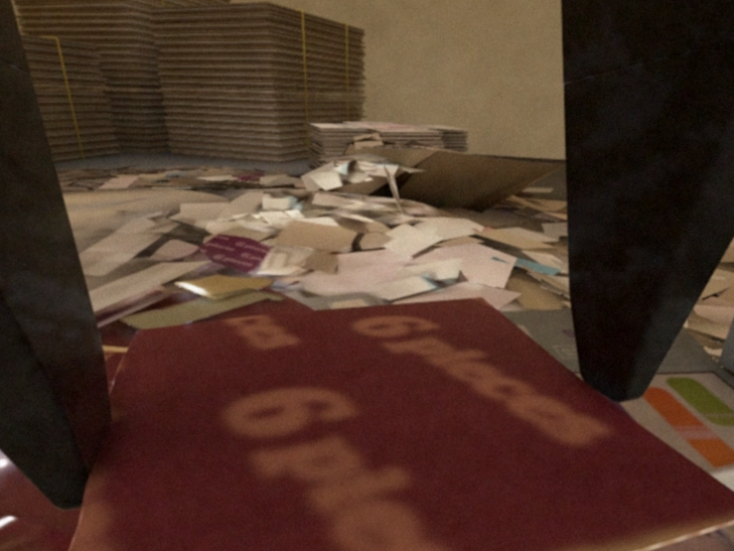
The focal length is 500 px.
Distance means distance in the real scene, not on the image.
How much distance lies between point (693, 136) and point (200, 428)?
75 mm

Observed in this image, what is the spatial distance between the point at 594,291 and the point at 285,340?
0.184ft

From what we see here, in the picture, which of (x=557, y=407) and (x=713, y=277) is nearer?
(x=557, y=407)

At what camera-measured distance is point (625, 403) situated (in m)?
0.262

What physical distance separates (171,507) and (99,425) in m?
0.017

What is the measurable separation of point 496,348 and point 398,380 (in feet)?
0.080

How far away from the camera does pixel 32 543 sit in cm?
19.1

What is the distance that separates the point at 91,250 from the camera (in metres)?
0.676

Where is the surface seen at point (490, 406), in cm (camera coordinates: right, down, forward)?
(1.9, 2.0, 7.3)

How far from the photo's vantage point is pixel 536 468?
58 millimetres

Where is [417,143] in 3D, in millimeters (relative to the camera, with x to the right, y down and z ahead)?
(116, -281, 1117)

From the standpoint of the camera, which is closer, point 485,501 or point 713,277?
point 485,501

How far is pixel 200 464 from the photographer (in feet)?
0.193

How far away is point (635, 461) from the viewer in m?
0.059

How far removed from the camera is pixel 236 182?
106.5 centimetres

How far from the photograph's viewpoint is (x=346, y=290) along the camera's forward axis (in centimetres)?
52.9

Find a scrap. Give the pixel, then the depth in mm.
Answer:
(218,284), 533 mm

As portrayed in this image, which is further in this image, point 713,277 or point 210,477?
point 713,277
